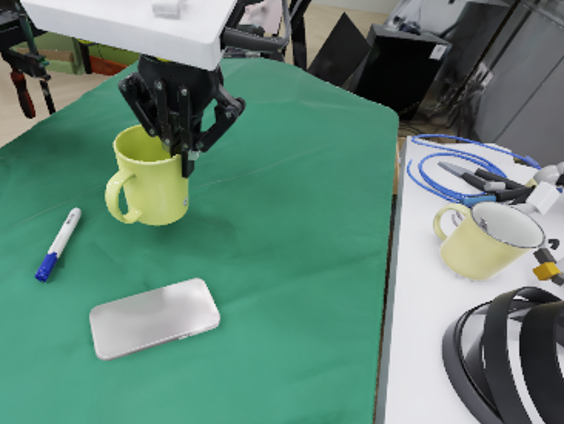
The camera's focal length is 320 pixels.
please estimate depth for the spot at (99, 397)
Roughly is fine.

The camera is 0.26 m from the spot at (99, 397).

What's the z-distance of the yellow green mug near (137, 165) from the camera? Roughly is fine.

Its depth is about 0.34 m.

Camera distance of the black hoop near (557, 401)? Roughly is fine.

About 0.35 m.

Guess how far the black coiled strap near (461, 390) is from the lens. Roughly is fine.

Close to 0.40 m.

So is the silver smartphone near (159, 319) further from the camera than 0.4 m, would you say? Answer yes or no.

No

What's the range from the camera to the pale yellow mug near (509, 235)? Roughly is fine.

Approximately 0.58 m.

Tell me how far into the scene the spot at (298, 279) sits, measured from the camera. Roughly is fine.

About 0.45 m from the camera.

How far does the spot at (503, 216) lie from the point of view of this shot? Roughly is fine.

Around 0.59 m.

